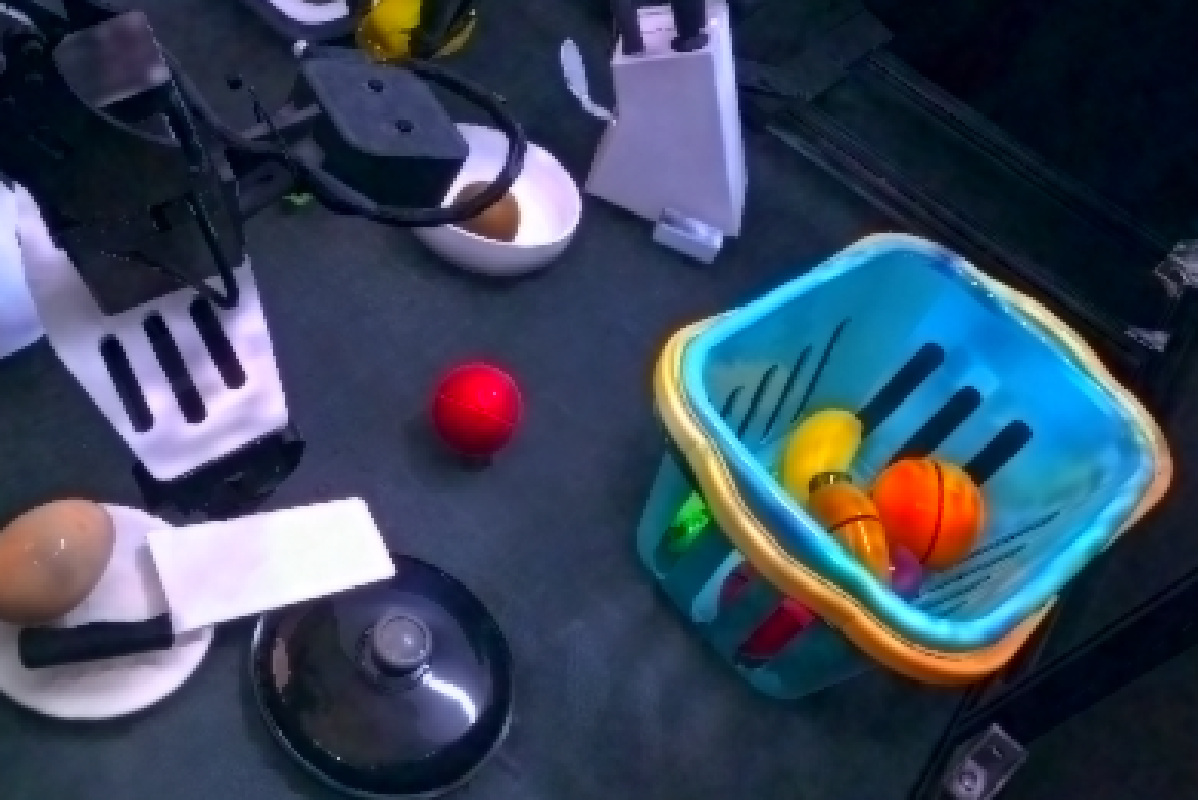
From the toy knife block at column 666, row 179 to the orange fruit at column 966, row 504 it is 28.2 centimeters.
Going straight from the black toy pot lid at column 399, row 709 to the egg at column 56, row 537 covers 15.7 centimeters.
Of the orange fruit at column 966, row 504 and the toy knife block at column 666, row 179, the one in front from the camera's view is the orange fruit.
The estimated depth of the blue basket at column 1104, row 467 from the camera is 56.1 centimeters.
